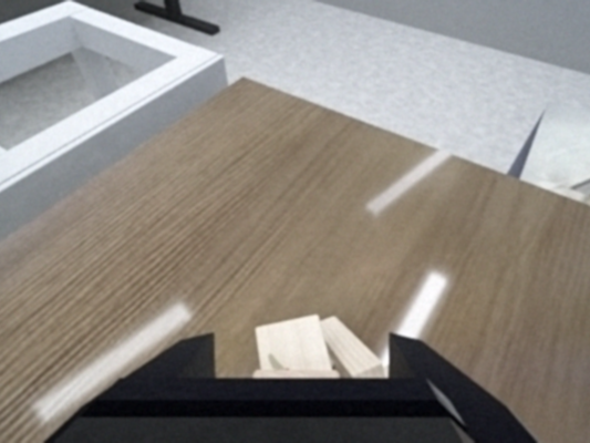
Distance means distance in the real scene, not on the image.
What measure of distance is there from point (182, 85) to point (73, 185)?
0.141 m

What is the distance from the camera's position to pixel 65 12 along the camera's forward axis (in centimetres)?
47.9

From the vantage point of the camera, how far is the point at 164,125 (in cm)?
37.9

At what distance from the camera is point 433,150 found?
0.315 metres

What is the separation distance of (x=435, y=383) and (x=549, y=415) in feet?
0.563

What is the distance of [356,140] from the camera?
0.325 meters

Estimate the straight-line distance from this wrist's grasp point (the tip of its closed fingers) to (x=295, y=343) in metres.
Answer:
0.055

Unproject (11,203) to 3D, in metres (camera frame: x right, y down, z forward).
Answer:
(-0.216, -0.014, 0.289)

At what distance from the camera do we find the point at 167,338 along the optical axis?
8.37 inches

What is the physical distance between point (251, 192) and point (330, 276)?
0.313 ft

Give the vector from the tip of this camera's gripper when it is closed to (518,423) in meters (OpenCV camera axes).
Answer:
(0.032, -0.011, -0.043)

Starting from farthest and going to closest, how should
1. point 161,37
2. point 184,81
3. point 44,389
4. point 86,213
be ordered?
point 161,37
point 184,81
point 86,213
point 44,389

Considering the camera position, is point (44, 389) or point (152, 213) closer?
point (44, 389)

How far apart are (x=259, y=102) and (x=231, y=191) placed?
123 mm

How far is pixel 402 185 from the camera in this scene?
28.8 cm

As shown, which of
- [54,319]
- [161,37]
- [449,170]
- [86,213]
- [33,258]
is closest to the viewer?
[54,319]

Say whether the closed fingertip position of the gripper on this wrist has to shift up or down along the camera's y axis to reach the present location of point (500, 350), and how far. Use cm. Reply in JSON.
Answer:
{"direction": "down", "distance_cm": 3.3}

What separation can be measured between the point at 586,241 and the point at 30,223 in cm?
39.8

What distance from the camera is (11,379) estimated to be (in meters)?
0.201

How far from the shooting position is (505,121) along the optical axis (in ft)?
5.206

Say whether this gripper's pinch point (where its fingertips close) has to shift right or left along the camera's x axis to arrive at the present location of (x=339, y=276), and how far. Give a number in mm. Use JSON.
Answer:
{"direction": "right", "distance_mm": 27}

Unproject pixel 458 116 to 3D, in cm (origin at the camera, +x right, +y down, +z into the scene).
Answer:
(74.6, -47.6, 161.1)

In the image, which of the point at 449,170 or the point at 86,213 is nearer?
the point at 86,213

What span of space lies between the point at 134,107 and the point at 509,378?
36.1cm

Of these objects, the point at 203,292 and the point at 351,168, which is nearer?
the point at 203,292

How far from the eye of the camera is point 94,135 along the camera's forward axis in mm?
321

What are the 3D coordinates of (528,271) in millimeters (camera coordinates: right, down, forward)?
(157, 34, 235)
